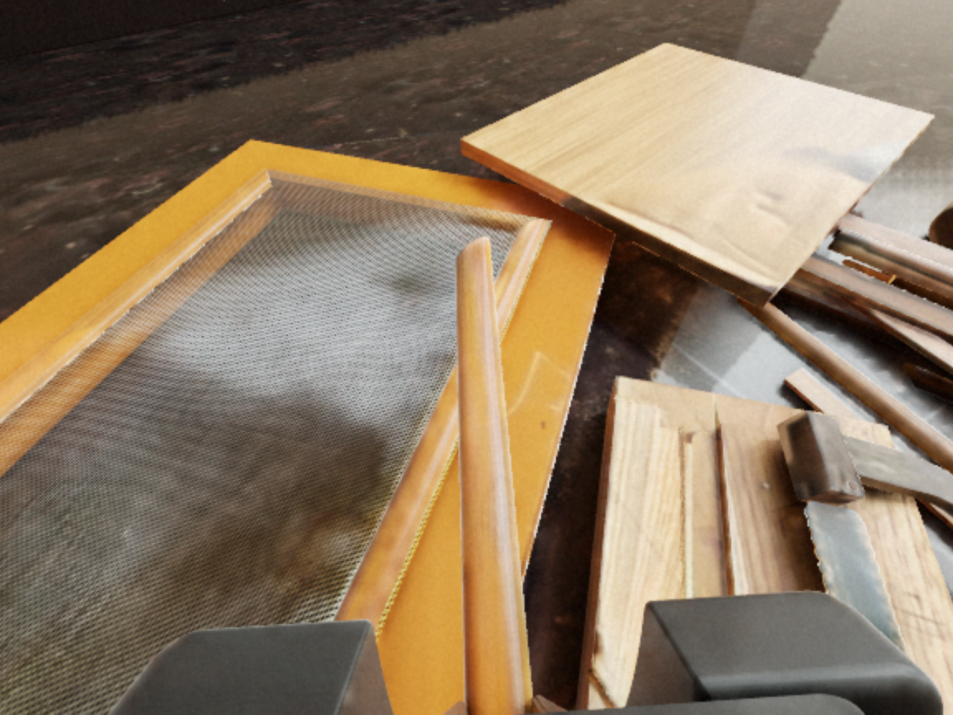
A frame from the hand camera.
What is the vertical displacement of the grey hacksaw seen at 816,444 from the gripper axis in the gripper's frame?
4.6 cm up
What is the vertical displacement of the wooden slab seen at 720,154 from the gripper axis in the gripper's frame?
21.1 cm up
What is the vertical displacement of the long wooden strip seen at 930,350 from the gripper axis in the gripper's frame?
6.9 cm up
Say whether the long wooden strip seen at 930,350 is left of the gripper.
no
How far is the long wooden strip seen at 930,350 in front of your fingers, counting only the direction they point?
around 17.4 cm
How should I move, left or right, to get my gripper in line with the grey hacksaw seen at 816,444?
right
